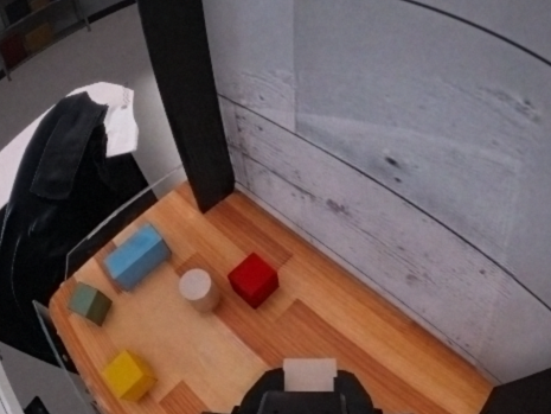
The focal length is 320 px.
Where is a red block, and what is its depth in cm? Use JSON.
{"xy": [245, 282], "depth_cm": 24.8}
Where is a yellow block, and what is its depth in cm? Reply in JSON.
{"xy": [133, 371], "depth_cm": 20.2}
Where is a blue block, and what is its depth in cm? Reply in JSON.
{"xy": [120, 261], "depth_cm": 25.2}
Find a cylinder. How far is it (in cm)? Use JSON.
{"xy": [202, 300], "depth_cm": 24.1}
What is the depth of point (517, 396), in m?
0.18
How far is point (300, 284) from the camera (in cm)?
28.2
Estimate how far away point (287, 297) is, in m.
0.27
